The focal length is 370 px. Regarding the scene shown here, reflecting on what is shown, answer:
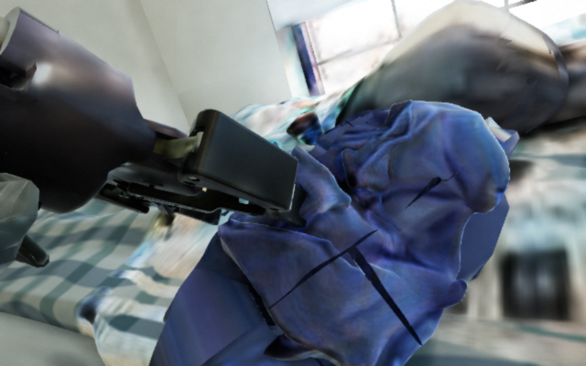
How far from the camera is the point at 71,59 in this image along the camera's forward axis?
0.142 meters

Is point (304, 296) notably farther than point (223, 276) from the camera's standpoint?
No

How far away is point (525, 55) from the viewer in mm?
526

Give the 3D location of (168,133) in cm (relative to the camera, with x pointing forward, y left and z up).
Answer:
(16.6, 5.6, 2.2)

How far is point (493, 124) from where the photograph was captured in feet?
0.857

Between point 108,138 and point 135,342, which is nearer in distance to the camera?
point 108,138

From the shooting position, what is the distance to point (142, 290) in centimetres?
46.7

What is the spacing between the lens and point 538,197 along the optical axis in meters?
0.340

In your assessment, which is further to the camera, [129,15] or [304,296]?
[129,15]

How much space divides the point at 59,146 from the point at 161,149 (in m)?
0.039

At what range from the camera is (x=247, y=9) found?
154.8cm

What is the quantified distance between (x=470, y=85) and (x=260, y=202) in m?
0.471

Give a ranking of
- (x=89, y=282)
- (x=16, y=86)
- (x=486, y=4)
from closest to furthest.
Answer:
(x=16, y=86) < (x=89, y=282) < (x=486, y=4)

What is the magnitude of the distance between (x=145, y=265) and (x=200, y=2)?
1456 millimetres

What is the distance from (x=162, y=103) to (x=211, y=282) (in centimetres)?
176.8

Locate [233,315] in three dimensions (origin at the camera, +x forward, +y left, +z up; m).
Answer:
(0.247, 0.039, -0.088)

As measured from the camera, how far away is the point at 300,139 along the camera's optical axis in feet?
2.750

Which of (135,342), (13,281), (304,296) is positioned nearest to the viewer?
(304,296)

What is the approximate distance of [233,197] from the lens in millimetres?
200

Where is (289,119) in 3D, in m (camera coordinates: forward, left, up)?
(1.113, 0.010, 0.191)

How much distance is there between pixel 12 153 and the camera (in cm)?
12.9

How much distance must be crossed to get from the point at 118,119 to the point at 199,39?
1.746m

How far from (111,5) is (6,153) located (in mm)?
1884
